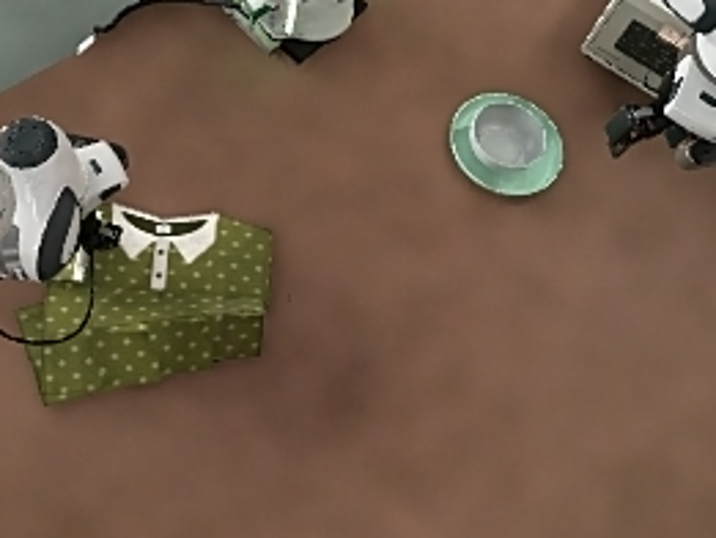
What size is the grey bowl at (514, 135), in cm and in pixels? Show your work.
Real size ≈ 11.7 cm
Edges: (480, 111), (533, 164)
Apparent size = √((533 - 480)² + (164 - 111)²) = 75 px
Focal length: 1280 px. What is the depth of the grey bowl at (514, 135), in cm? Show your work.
Distance from the camera = focal length × real size / apparent size = 1280 × 11.7 / 75 = 199.7 cm
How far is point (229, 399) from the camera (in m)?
1.76
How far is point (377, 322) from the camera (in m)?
1.85
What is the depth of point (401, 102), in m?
2.04
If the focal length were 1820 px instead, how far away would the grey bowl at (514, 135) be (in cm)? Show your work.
Distance from the camera = focal length × real size / apparent size = 1820 × 11.7 / 75 = 283.9 cm
